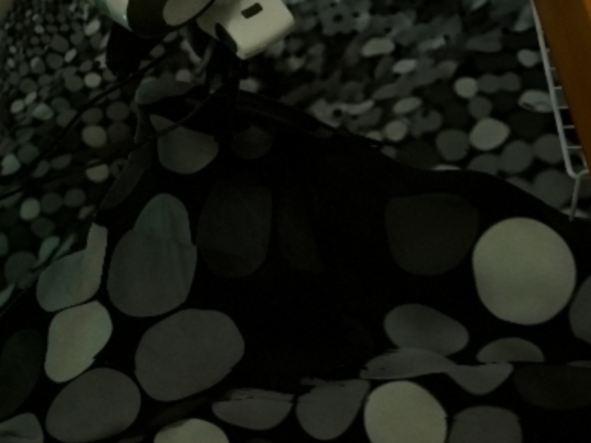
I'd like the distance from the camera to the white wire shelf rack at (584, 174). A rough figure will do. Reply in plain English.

The camera is 5 feet from the white wire shelf rack at (584, 174).

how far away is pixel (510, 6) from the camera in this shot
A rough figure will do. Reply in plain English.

Depth: 6 feet.

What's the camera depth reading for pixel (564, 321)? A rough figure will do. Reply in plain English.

Roughly 5 feet.

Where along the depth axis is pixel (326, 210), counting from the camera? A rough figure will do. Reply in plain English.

Roughly 5 feet.

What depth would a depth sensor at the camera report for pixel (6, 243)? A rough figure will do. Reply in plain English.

Estimated at 5 feet.

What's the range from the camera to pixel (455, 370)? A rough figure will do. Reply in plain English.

Roughly 5 feet.

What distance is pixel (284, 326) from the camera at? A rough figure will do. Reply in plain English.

Depth: 5 feet.

